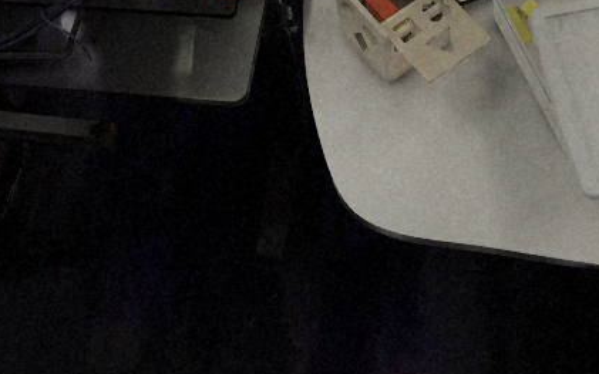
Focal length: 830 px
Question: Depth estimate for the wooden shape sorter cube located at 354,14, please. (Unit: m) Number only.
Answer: 1.35

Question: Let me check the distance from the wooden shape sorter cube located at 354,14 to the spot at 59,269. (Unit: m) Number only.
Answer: 1.20

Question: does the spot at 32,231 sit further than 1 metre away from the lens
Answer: yep

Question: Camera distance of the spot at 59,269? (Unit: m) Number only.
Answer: 2.18

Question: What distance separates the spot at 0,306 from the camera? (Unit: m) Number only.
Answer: 2.16

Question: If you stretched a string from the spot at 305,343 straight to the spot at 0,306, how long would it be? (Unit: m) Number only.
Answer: 0.79

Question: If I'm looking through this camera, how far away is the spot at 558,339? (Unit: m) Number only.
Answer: 1.95

